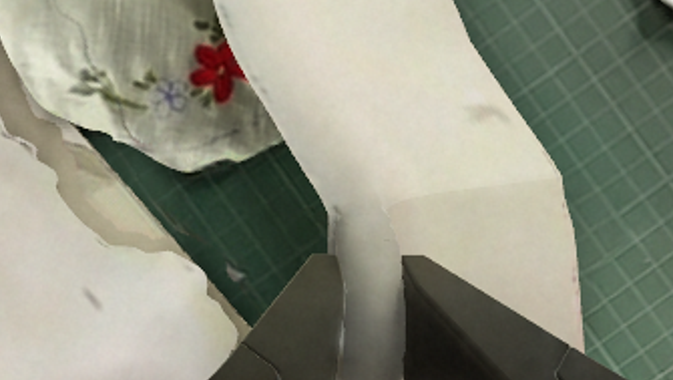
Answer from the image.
In this picture, how far from the camera is pixel (430, 51) in cm? 19.9 cm
What's the camera's distance to pixel (73, 294) in cm? 22.0 cm
What's the distance from my viewpoint to pixel (228, 206) in cm? 22.9 cm
Depth to pixel (17, 123), please. Use cm. 21.8 cm
Say the depth of pixel (400, 139). Use cm. 15.9 cm
How much is the distance from pixel (73, 294) to pixel (17, 123) in cm? 5.9 cm
